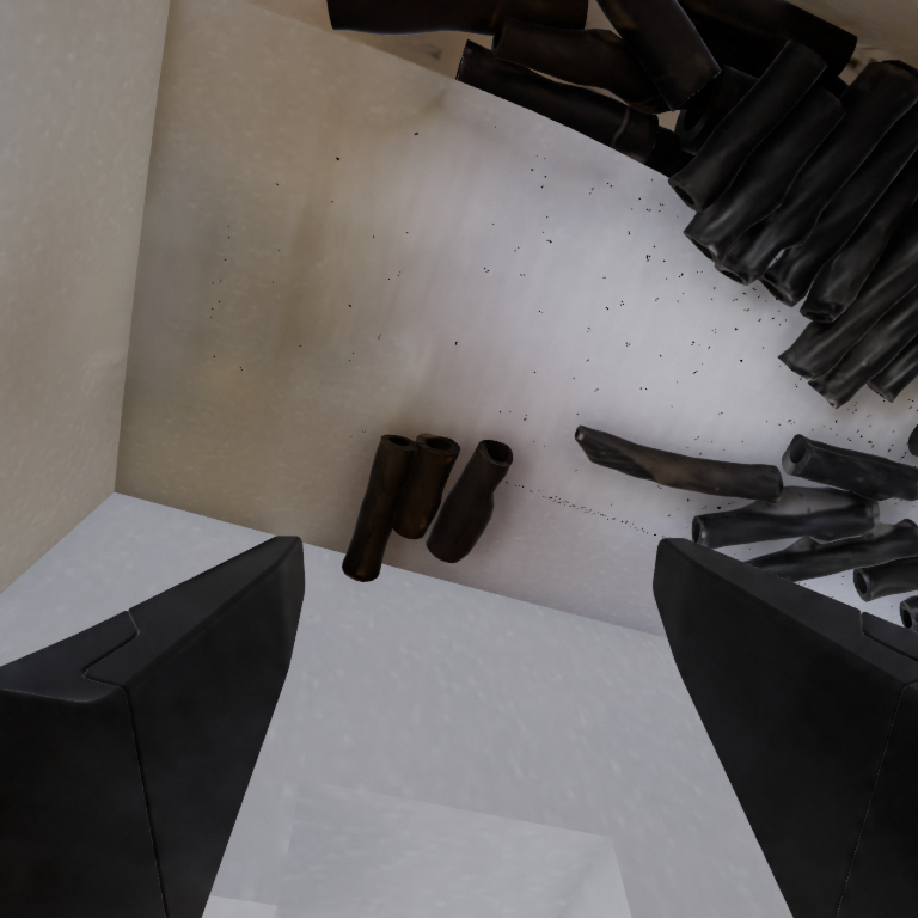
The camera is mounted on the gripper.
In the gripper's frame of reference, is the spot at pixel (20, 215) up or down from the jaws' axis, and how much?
5.6 cm up
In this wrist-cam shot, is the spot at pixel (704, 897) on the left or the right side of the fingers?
right
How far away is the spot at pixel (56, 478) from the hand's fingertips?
12.4 cm
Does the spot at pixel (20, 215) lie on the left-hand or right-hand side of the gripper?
left
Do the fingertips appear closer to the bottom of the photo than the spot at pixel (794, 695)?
no
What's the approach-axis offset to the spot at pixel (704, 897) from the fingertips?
1.4 cm
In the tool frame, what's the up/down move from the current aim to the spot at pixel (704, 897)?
9.8 cm down
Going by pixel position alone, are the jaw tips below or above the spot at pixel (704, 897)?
above
